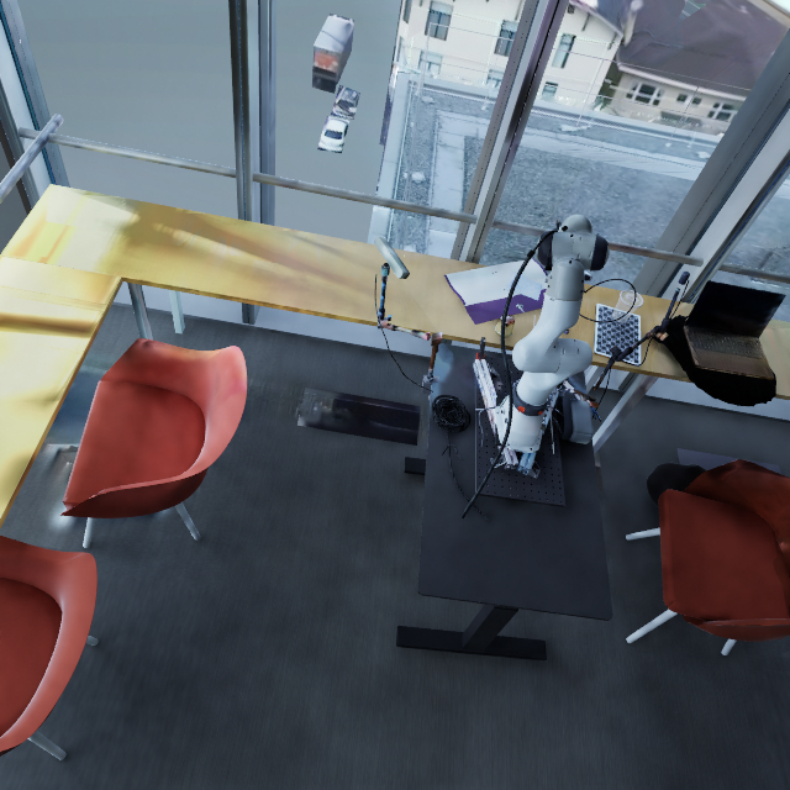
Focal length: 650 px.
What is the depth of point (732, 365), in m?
2.652
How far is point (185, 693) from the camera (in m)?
2.330
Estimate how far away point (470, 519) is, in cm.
209.8
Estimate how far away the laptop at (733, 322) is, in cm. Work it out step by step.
Real size ~ 35.6 cm
Edges: (725, 372), (739, 286)
Size in the image = sqrt((739 - 725)**2 + (372 - 286)**2) = 87 px
Depth = focal length * real size / size in the image = 650 * 35.6 / 87 = 266.0 cm
